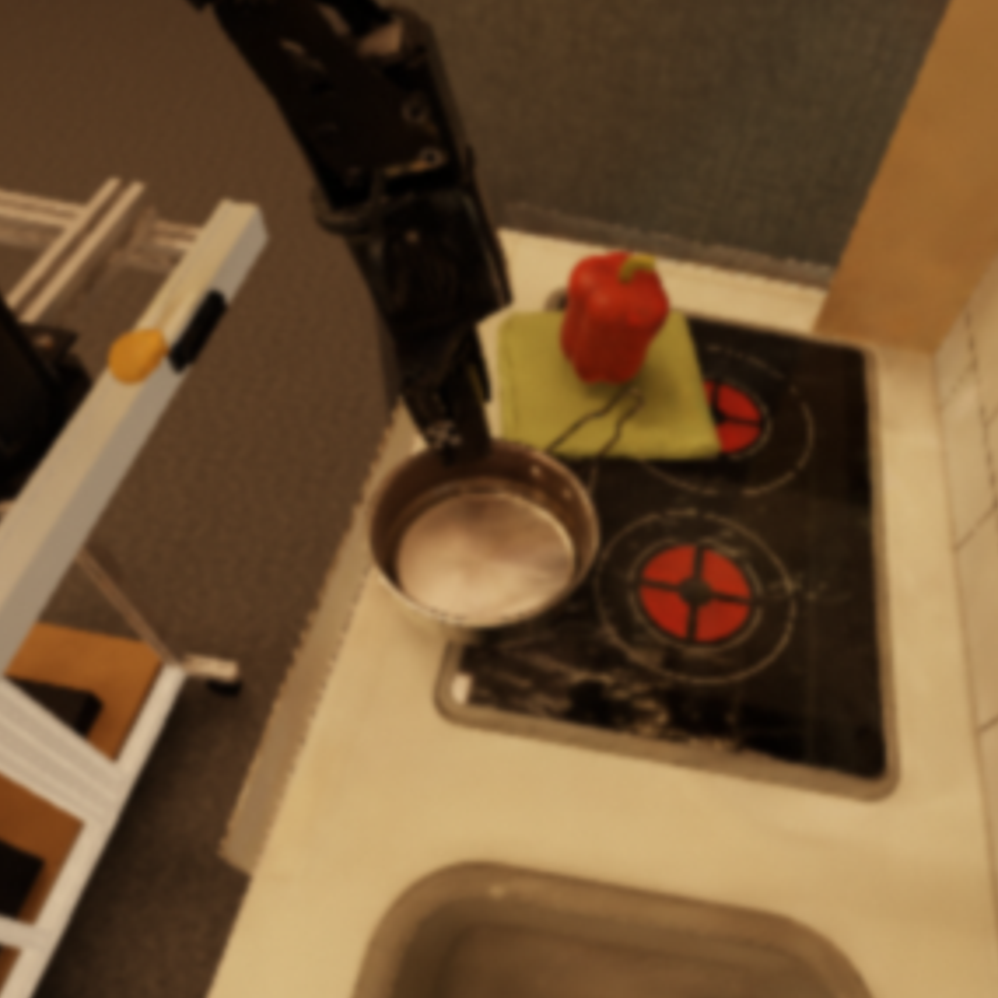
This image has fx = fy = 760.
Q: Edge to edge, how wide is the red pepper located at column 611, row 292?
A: About 5.0 cm.
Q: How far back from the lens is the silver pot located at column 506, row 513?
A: About 35.9 cm.
